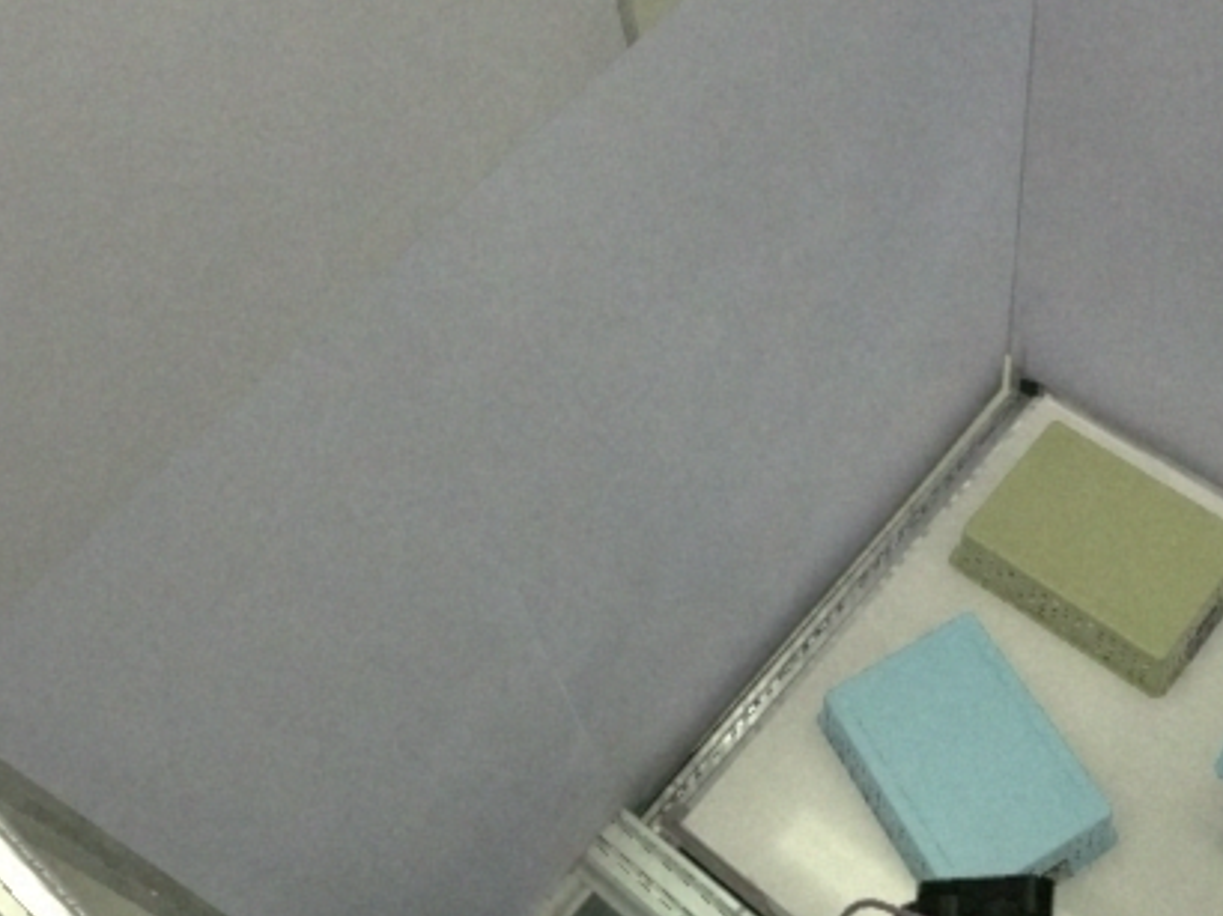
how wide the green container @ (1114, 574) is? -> It's about 29 centimeters across.
